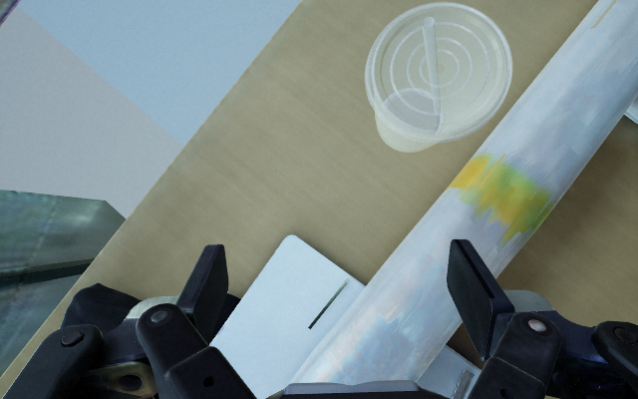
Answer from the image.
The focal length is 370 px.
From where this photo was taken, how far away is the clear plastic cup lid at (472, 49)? About 247 mm.
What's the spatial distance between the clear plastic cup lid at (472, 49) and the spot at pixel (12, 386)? Roughly 276 mm in a straight line.
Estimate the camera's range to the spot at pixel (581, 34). Somewhere near 302 mm.
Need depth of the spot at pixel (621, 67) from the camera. 284 mm from the camera.
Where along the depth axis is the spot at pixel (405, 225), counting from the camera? Roughly 358 mm.
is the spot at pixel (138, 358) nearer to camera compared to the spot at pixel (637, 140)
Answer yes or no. Yes.
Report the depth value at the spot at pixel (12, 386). About 79 mm from the camera.
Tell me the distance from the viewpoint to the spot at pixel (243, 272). 368 mm from the camera.
